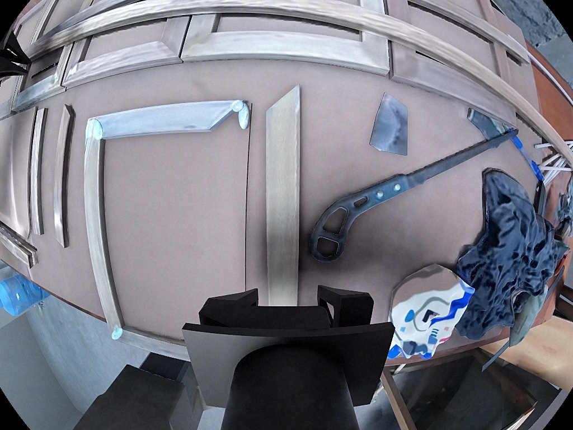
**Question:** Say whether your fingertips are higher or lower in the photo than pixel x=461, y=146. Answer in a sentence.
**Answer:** The fingertips are lower in the photo.

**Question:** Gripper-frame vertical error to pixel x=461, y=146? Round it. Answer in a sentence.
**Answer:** In the gripper's frame, pixel x=461, y=146 sits relative to its pointing line, up or down, at 15 cm up.

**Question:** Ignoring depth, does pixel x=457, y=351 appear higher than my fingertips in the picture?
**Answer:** No.

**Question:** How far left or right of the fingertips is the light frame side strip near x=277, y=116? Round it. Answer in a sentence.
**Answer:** The side offset from the fingertips to the light frame side strip near x=277, y=116 works out to 1 cm to the left.

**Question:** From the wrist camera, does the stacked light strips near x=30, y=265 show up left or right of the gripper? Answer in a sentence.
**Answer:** Horizontally, the stacked light strips near x=30, y=265 is offset from the gripper to the left.

